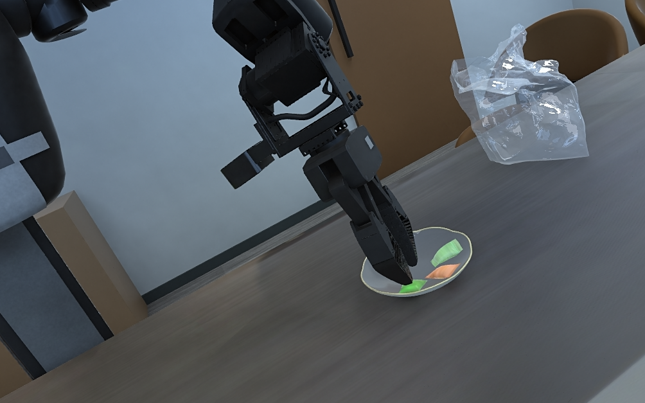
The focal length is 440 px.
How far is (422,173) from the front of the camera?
93.4cm

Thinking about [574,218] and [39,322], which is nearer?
[574,218]

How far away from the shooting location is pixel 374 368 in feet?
1.605

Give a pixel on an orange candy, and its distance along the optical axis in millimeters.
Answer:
[444, 270], 566 millimeters

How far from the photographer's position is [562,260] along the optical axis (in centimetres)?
53.3

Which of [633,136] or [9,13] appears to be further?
[633,136]

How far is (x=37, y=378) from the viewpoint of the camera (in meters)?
0.756

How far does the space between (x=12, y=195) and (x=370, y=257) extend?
1.534ft

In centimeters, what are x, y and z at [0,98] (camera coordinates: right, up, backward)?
(-40.7, 13.1, -56.0)

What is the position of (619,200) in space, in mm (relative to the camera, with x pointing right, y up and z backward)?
(401, 1, -597)

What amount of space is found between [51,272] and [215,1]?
61.6 cm

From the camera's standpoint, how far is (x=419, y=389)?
0.442 meters

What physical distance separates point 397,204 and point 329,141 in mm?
124

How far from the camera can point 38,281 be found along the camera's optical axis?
2.592ft

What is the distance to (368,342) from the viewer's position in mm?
530

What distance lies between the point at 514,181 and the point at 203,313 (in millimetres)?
571

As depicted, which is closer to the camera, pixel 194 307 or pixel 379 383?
pixel 379 383

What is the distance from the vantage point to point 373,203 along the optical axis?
458mm
